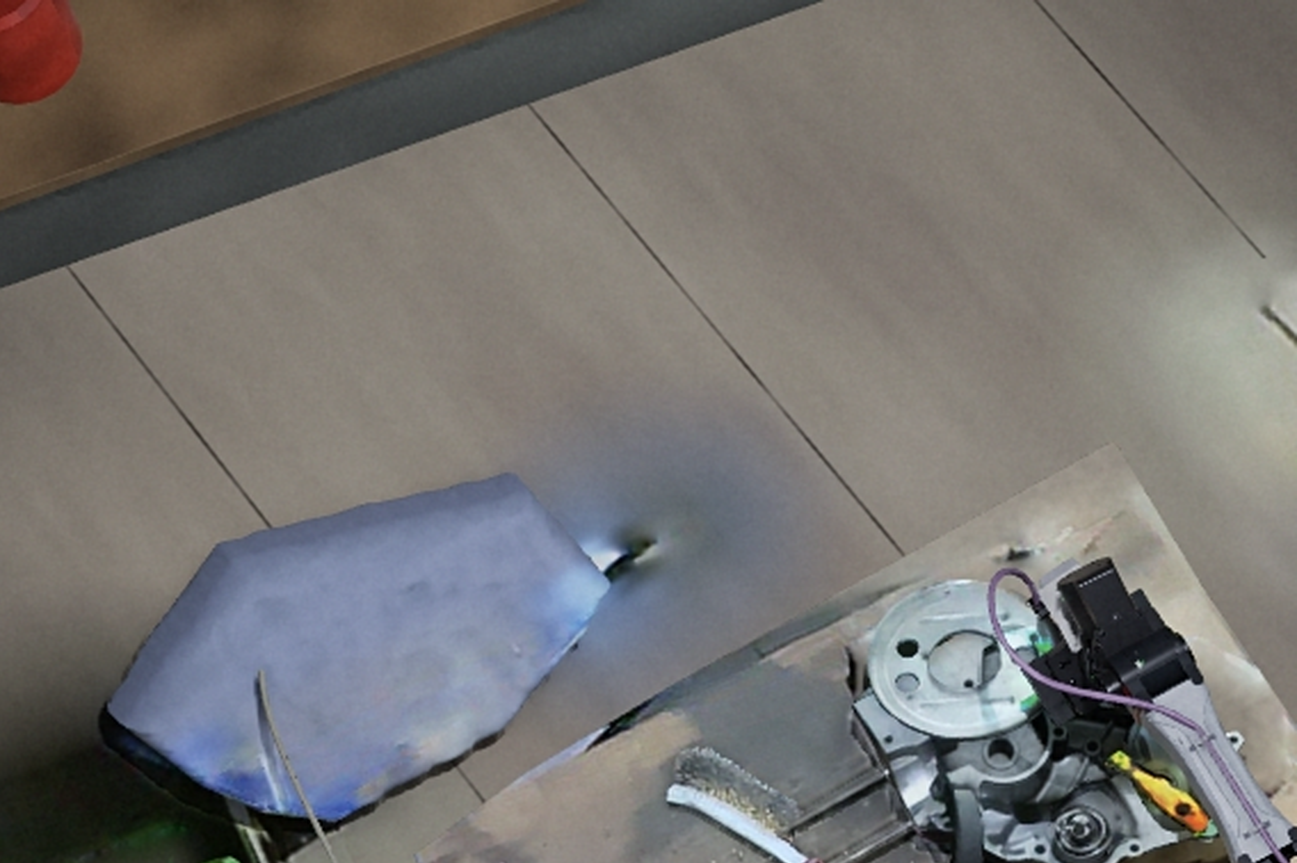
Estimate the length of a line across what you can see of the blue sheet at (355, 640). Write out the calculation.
Physical span ≈ 50.1 cm
Edge pixels: (155, 748), (563, 528)
Span in the image = √((563 - 155)² + (748 - 528)²) = 464 px
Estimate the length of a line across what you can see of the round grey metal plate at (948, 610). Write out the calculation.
Physical span ≈ 16.6 cm
Edge pixels: (912, 593), (975, 741)
Span in the image = √((975 - 912)² + (741 - 593)²) = 161 px
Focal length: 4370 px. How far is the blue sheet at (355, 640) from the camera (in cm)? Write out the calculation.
Distance from the camera = focal length × physical span / span in the image = 4370 × 50.1 / 464 = 471.8 cm
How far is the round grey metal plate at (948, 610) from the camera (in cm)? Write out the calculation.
Distance from the camera = focal length × physical span / span in the image = 4370 × 16.6 / 161 = 450.6 cm
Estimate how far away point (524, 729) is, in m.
4.782
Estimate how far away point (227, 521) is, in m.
4.882
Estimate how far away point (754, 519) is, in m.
4.839
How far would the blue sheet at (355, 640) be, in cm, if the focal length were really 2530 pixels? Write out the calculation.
Distance from the camera = focal length × physical span / span in the image = 2530 × 50.1 / 464 = 273.2 cm
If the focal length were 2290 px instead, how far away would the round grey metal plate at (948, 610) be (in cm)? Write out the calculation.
Distance from the camera = focal length × physical span / span in the image = 2290 × 16.6 / 161 = 236.1 cm
